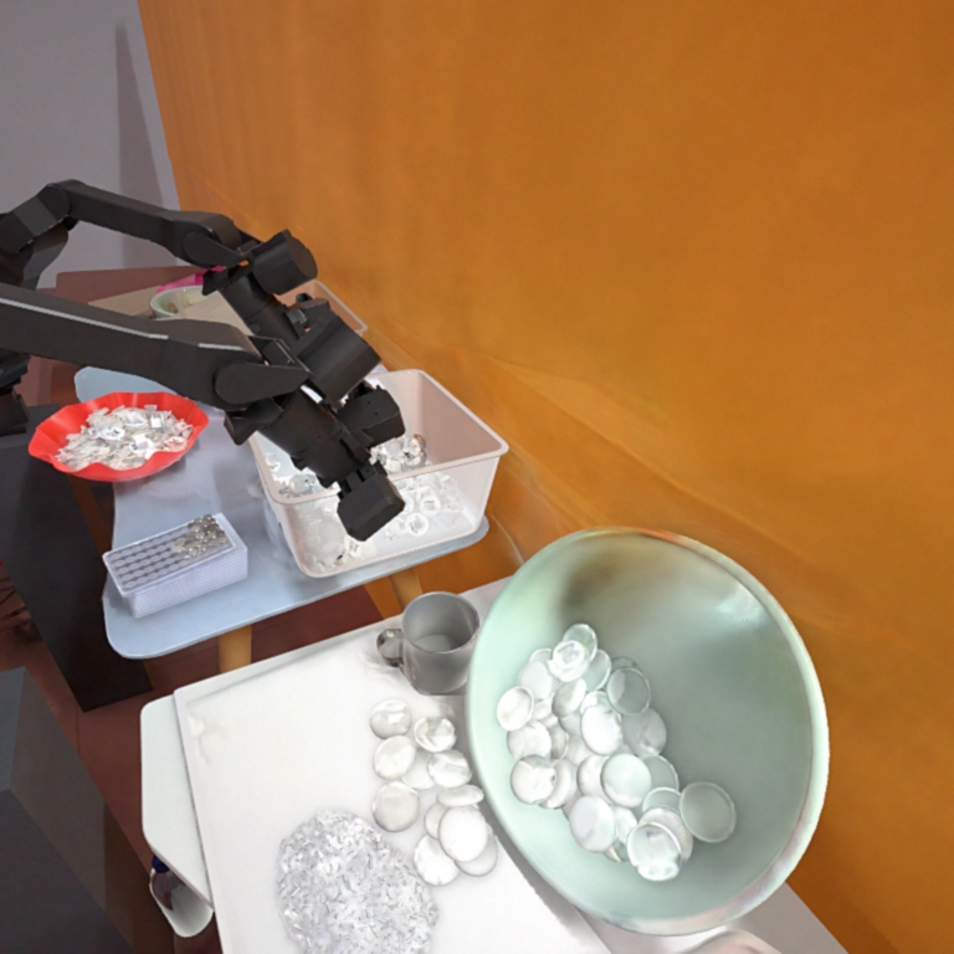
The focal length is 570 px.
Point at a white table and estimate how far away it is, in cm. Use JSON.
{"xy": [169, 810], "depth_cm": 54.2}
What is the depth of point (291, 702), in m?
0.635
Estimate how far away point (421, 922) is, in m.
0.478
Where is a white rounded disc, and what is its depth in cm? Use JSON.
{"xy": [447, 762], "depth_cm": 57.2}
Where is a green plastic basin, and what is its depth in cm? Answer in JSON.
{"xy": [723, 729], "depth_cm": 51.7}
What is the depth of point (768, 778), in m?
0.482
